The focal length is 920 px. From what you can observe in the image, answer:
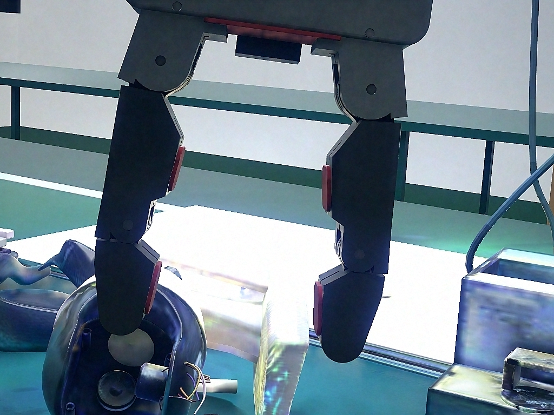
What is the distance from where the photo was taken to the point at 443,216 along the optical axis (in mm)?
1705

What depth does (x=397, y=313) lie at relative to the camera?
1.037 metres

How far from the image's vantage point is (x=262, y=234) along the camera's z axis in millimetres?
1403

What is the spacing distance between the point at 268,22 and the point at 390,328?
1.758ft

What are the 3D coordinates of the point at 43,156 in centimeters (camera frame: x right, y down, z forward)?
(-55.6, -12.2, 217.7)

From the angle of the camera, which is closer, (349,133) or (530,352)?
(349,133)

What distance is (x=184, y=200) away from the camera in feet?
5.635

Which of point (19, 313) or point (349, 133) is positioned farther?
point (19, 313)

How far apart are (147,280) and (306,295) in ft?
1.879

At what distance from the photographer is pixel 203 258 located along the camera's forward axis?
4.065 ft

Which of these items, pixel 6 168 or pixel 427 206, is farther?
pixel 6 168

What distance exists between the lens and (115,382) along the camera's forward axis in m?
0.698

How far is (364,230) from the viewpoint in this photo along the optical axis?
52.9cm

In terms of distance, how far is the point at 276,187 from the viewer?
1.929m

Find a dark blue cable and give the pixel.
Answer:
(470, 253)

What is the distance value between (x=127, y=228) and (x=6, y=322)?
409 millimetres

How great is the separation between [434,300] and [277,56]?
0.604 m

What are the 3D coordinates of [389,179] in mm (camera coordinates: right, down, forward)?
(65, -16, 527)
